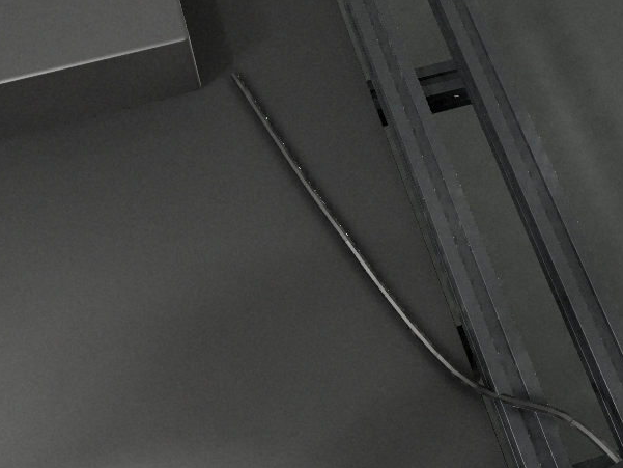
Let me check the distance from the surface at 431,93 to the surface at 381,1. 8.8 cm
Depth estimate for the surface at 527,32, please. 173.6 cm
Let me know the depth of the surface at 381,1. 80.7 cm
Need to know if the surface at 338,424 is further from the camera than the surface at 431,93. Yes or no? no
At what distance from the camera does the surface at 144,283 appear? 73.2 cm
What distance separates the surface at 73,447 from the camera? 68.1 cm
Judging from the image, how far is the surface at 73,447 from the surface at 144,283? 12.5 cm
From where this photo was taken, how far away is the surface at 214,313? 71.9 cm
